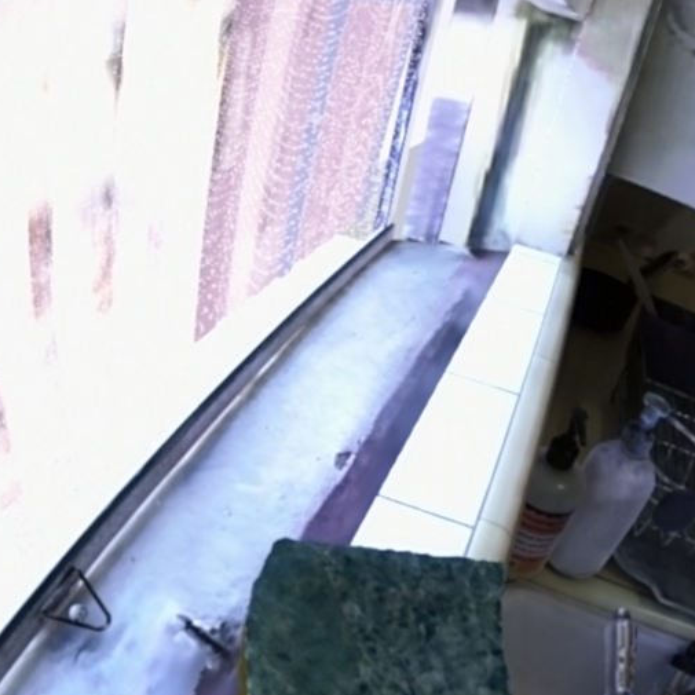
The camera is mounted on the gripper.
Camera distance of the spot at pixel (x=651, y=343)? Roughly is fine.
77 cm
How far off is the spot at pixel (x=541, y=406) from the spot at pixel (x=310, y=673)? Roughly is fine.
23 cm
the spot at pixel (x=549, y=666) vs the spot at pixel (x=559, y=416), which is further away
the spot at pixel (x=559, y=416)
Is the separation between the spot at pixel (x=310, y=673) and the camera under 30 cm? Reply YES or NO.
YES
